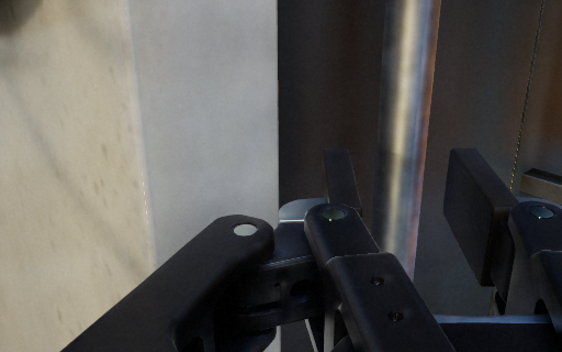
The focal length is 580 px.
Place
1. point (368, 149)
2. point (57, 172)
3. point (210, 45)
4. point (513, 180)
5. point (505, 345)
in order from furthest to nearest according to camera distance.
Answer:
point (513, 180) → point (368, 149) → point (57, 172) → point (210, 45) → point (505, 345)

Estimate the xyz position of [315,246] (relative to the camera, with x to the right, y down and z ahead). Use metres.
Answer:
(0.007, 0.014, 0.112)

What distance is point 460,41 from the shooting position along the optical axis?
0.228 metres

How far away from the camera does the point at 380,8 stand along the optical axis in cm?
19.0

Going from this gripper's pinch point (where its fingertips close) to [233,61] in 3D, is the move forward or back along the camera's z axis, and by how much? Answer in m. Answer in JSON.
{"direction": "back", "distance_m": 0.037}

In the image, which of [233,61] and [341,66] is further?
[341,66]

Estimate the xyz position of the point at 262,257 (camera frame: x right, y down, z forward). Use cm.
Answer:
(-0.4, 1.6, 11.3)

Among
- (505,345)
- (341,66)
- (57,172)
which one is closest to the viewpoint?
(505,345)

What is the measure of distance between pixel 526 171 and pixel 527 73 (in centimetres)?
5.9

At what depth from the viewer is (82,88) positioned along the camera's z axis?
0.442 ft

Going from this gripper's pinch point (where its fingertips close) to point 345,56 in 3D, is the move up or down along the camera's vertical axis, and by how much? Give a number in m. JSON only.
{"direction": "up", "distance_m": 0.039}

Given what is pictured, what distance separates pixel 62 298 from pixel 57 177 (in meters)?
0.054

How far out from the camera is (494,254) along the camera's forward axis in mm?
133

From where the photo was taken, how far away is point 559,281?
92mm

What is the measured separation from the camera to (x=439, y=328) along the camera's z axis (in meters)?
0.083

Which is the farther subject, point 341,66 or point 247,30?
point 341,66

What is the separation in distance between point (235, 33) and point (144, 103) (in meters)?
0.027

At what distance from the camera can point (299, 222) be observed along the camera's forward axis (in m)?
0.130

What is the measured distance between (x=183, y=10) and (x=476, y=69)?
160 millimetres

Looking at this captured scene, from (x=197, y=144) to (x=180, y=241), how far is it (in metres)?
0.023

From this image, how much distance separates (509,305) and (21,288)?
199mm

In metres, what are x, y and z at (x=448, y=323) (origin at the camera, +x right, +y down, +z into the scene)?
(0.027, 0.024, 0.094)

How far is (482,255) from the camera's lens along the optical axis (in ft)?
0.448

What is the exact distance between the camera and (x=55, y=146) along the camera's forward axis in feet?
0.526

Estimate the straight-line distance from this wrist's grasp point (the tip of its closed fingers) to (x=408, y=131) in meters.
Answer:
0.014

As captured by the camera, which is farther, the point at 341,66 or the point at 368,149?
the point at 368,149

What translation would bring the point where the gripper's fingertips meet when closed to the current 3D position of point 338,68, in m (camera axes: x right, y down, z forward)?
(-0.015, -0.035, 0.018)
